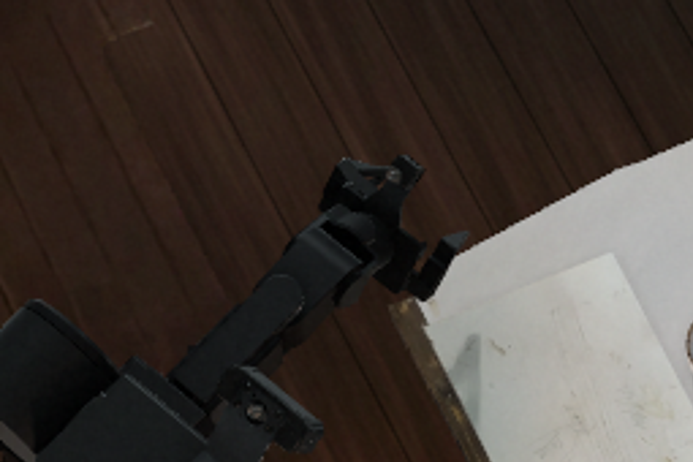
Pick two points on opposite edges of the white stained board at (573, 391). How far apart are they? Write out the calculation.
Real size ≈ 20.3 cm
Opposite edges: (478, 440), (662, 347)
Apparent size = √((662 − 478)² + (440 − 347)²) = 206 px
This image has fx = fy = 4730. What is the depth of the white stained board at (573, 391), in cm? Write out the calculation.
Distance from the camera = focal length × real size / apparent size = 4730 × 20.3 / 206 = 466.1 cm
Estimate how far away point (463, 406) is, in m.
4.62
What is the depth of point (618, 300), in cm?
465.9
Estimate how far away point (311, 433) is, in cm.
392.6
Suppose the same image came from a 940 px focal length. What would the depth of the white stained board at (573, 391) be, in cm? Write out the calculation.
Distance from the camera = focal length × real size / apparent size = 940 × 20.3 / 206 = 92.6 cm
